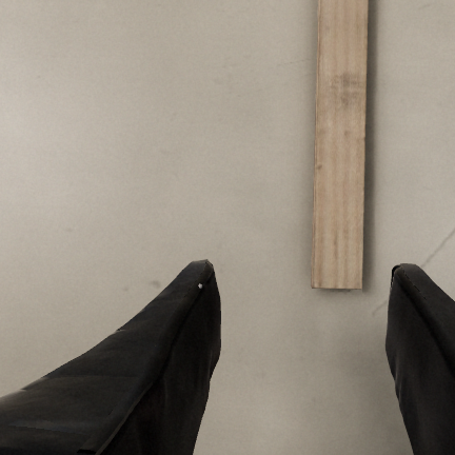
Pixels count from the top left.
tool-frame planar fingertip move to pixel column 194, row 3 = Left 41 mm, then up 56 mm.
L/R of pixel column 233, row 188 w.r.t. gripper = Left.
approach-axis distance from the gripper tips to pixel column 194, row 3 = 103 mm.
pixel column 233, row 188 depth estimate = 183 mm.
